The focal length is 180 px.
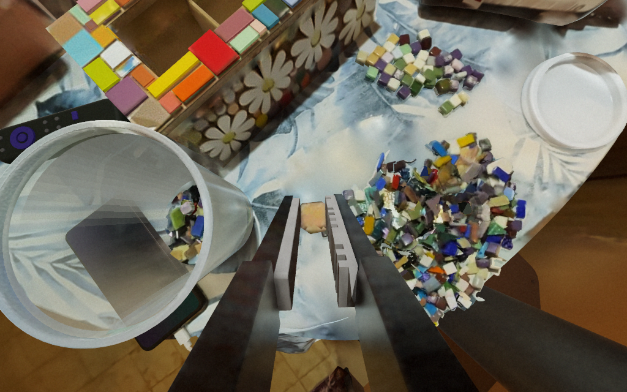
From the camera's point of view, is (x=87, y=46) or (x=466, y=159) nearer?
(x=87, y=46)

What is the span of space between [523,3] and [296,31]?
0.887 feet

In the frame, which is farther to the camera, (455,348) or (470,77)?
(455,348)

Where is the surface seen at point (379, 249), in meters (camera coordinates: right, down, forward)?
(0.075, 0.060, 0.207)

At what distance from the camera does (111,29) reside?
138 millimetres

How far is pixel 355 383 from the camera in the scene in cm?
87.1

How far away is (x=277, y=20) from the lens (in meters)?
0.132

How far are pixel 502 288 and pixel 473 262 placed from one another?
24.60 inches

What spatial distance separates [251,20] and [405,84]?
181 mm

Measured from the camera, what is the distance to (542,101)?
224 millimetres

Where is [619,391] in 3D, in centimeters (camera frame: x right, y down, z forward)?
(34.1, 21.7, 20.5)

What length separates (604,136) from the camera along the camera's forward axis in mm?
219

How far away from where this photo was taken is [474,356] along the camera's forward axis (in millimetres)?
371

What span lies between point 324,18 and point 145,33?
165 mm

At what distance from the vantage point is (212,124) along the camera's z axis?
0.161 metres

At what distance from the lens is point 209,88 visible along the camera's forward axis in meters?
0.128

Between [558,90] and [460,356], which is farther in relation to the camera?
[460,356]

